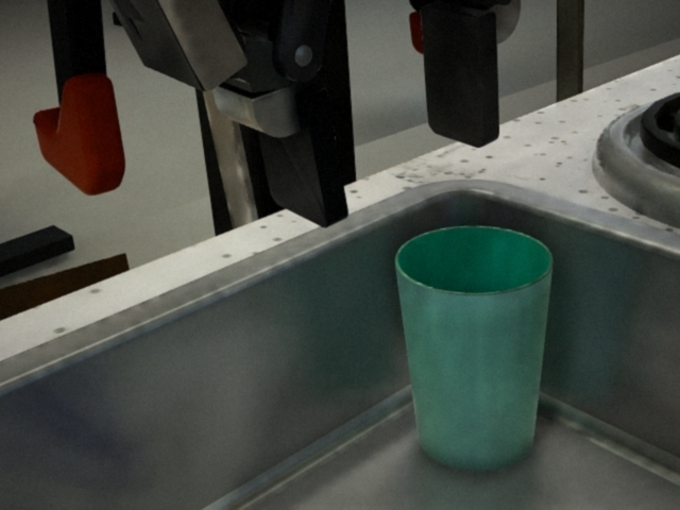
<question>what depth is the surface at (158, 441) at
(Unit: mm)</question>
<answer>274 millimetres</answer>
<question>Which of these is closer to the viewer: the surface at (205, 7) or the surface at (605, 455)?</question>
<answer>the surface at (205, 7)</answer>
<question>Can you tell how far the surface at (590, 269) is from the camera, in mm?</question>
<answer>307 millimetres</answer>
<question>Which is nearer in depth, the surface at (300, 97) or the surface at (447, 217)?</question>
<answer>the surface at (300, 97)</answer>
